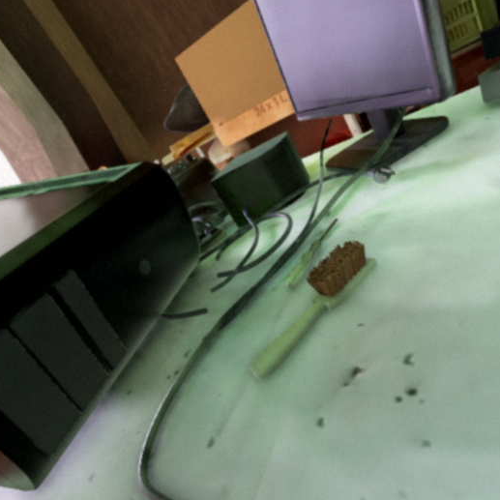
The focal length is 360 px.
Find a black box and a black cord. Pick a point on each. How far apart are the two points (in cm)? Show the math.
Black box: pixel (271, 182), depth ~ 59.1 cm
Black cord: pixel (256, 262), depth ~ 46.5 cm
Offset across the image ~ 13.7 cm
Depth offset = 59.1 - 46.5 = 12.6 cm
Total distance = sqrt(offset across the image**2 + depth offset**2) = sqrt(13.7**2 + 12.6**2) = 18.6 cm
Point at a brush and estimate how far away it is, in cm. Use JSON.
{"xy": [334, 278], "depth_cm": 30.5}
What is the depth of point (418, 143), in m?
0.528
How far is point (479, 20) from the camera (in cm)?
103.9
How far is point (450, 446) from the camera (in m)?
0.176
